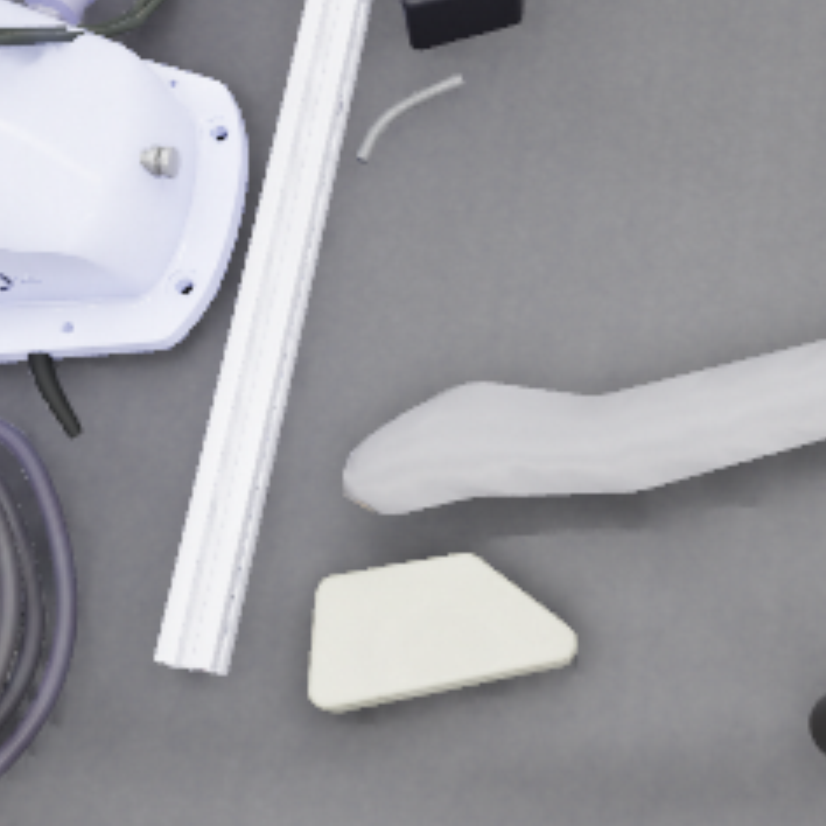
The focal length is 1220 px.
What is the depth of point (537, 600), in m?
0.536
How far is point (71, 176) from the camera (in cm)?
51.1
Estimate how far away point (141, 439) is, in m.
0.564
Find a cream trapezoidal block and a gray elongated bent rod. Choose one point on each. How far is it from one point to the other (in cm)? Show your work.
Cream trapezoidal block: at (442, 614), depth ≈ 51.0 cm
Gray elongated bent rod: at (820, 400), depth ≈ 50.6 cm
Gap across the image ≈ 18.0 cm
Depth gap = 51.0 − 50.6 = 0.4 cm
Distance = √(gap across the image² + depth gap²) = √(18.0² + 0.4²) = 18.0 cm
